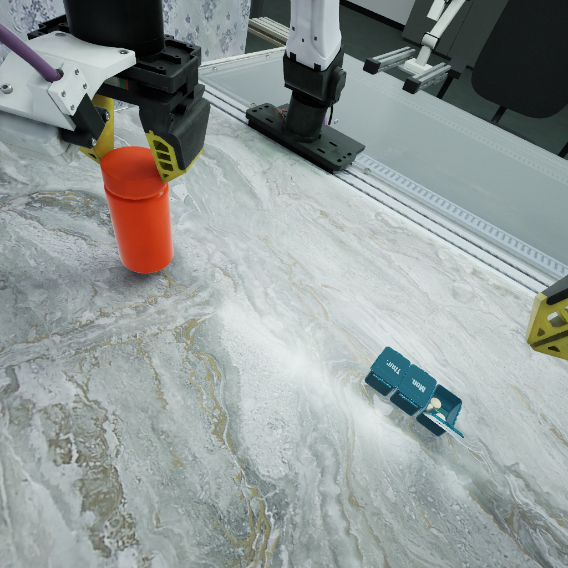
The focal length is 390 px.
* **d(the orange pill bottle at 143,254, the teal pill organizer at 409,384) (centimeters):** 28
* **sensor-to-spot at pixel 108,405 distance (centimeters):** 31
* **Euclidean distance the orange bottle cap at 133,175 to the spot at pixel 286,265 (centimeters):** 21
* **Euclidean distance the spot at pixel 263,26 to the spot at pixel 40,264 (centimeters):** 102
* **the spot at pixel 263,26 compared to the orange bottle cap at 133,175, nearer:** orange bottle cap at 133,175
